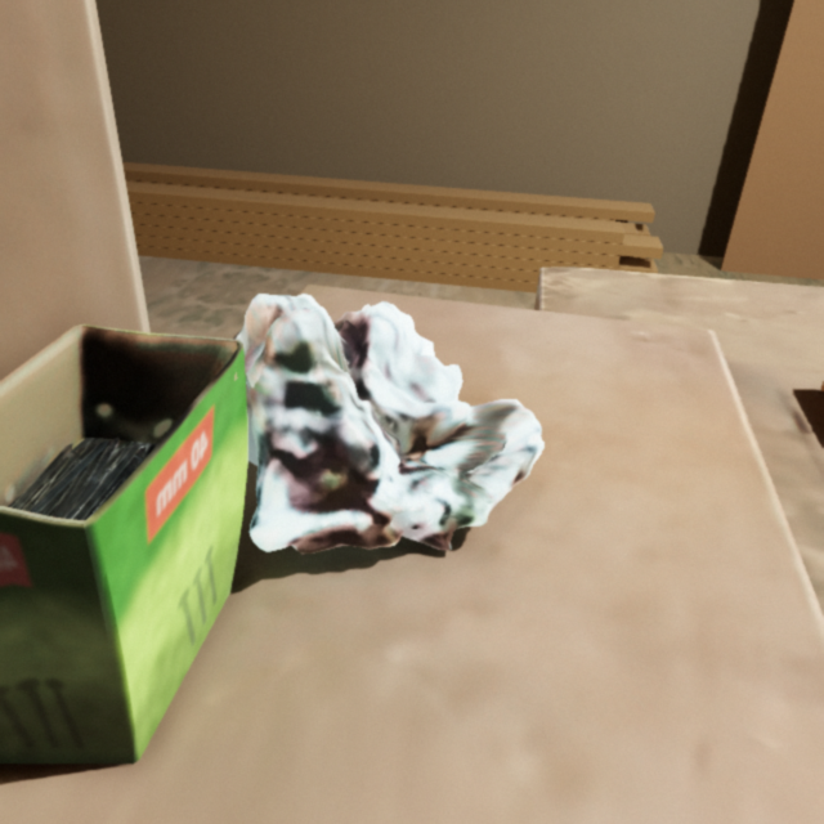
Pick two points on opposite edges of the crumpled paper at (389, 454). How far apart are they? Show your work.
Physical size ≈ 8.1 cm
Edges: (386, 302), (391, 545)
Size in pixels = √((391 - 386)² + (545 - 302)²) = 243 px
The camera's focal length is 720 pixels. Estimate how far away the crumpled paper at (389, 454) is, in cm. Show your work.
Depth = focal length · physical size / size in pixels = 720 · 8.1 / 243 = 24.0 cm
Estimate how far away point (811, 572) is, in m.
0.25
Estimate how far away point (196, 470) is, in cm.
17.5
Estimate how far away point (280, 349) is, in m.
0.21
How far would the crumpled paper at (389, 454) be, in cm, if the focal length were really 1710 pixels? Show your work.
Depth = focal length · physical size / size in pixels = 1710 · 8.1 / 243 = 57.0 cm
